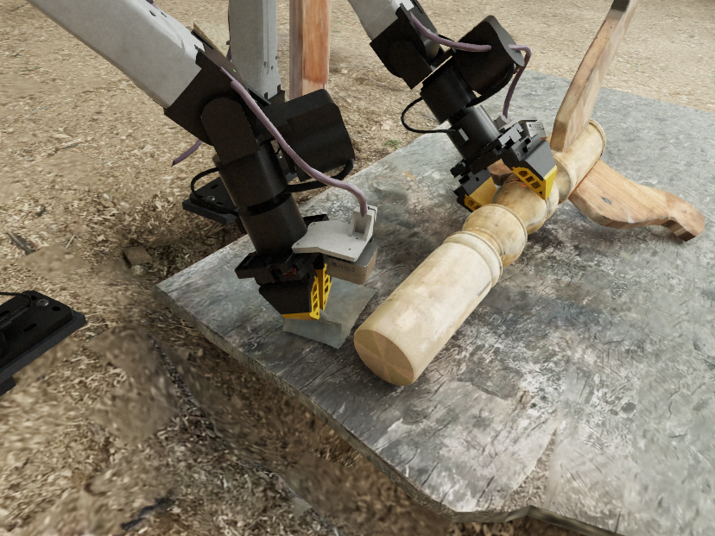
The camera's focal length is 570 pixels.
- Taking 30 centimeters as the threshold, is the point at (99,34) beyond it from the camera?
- yes
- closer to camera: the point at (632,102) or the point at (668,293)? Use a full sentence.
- Depth-wise, of the point at (632,102) and the point at (668,293), the nearer is the point at (668,293).
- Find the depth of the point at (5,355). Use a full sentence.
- The point at (5,355) has a depth from the camera of 58.6 centimeters.
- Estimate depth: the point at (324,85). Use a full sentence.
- The point at (324,85) sits 107.3 centimeters from the camera.
